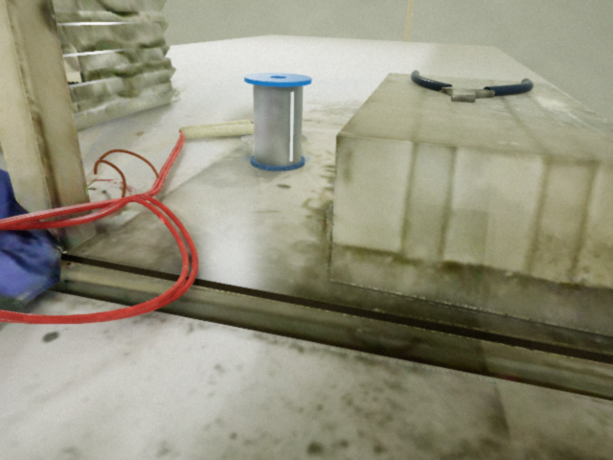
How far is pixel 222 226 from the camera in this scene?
12.88 inches

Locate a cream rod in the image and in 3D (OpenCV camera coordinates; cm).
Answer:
(240, 129), at (-8.0, -12.2, 55.4)

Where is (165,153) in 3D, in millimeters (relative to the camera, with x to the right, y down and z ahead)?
(-150, -81, 482)

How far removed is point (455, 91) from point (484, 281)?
0.20 metres

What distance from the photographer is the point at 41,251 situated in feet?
0.82

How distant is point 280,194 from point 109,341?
0.21 meters

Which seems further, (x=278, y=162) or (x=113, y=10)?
(x=113, y=10)

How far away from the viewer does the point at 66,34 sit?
0.52 m

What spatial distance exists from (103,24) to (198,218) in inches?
14.66

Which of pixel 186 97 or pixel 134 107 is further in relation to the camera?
pixel 186 97

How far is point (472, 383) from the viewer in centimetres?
19.3

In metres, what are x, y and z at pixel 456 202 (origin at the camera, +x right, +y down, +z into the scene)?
(0.078, -0.014, 0.236)

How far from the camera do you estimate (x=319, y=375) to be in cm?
19.4

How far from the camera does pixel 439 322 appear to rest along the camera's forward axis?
0.23m

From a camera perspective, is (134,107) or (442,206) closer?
(442,206)

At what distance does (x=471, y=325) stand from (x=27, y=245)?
9.53 inches

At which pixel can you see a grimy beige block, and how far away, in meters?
(544, 199), 0.227 meters

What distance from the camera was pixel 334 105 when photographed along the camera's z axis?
0.76 m

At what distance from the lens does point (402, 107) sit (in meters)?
0.33
